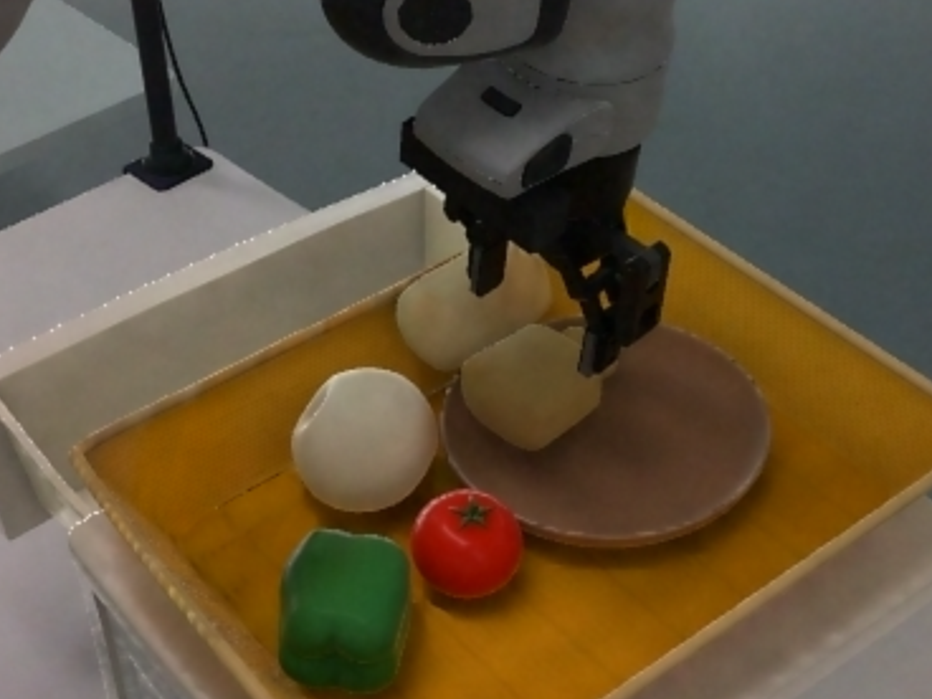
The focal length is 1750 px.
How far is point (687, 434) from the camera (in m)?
1.067
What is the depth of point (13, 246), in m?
1.761
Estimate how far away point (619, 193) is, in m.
0.894
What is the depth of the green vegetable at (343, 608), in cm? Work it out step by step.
Physical span: about 8.0 cm
Opposite edges: (337, 688), (350, 534)
Span in pixels = sqrt((350 - 337)^2 + (688 - 534)^2) = 155 px
Distance from the camera = focal length * physical span / span in pixels = 1750 * 8.0 / 155 = 90.3 cm
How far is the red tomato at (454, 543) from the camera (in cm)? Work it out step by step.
Physical span: about 6.0 cm
Opposite edges: (410, 543), (521, 543)
Span in pixels = 521 - 410 = 111 px
Distance from the camera = focal length * physical span / span in pixels = 1750 * 6.0 / 111 = 94.6 cm
